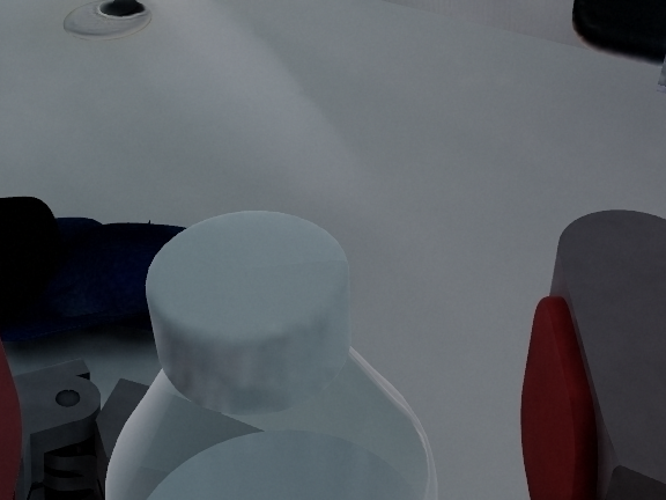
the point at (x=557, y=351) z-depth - 12 cm
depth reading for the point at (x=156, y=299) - 15 cm
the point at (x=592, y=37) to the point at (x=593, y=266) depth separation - 56 cm
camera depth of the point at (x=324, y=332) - 15 cm
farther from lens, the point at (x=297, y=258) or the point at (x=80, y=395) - The point at (x=80, y=395)
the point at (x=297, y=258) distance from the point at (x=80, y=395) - 11 cm
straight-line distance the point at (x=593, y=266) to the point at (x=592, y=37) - 59 cm
